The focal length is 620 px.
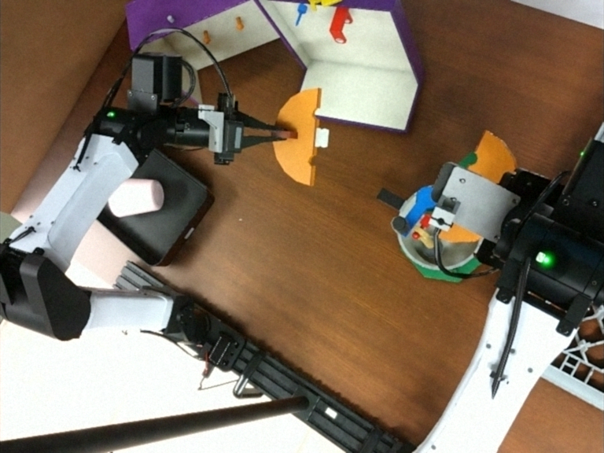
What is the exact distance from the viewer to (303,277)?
108.8 centimetres

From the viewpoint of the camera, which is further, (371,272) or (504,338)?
(371,272)

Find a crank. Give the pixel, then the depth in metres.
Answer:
(422, 195), 0.820 metres

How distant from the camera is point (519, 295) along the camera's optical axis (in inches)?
18.01

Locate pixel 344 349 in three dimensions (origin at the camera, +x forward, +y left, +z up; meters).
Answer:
(1.034, -0.070, -0.205)

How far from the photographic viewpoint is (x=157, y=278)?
1190 millimetres

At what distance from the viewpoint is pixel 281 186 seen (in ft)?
3.754

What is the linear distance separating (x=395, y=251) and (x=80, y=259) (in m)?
0.647

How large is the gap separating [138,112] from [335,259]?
1.417 ft

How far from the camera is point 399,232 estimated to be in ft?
2.613

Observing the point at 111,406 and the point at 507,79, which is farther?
the point at 111,406

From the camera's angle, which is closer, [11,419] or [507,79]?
[507,79]

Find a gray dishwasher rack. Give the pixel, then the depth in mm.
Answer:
(572,384), 890 mm

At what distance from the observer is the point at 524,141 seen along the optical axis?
1.011 meters

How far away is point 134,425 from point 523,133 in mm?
759

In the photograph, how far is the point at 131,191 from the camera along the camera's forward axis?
3.850 ft

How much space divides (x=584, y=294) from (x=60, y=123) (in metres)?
1.200

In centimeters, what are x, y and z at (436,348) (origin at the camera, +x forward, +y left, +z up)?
(98.4, -21.3, -19.4)

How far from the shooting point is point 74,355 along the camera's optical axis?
2.099 metres
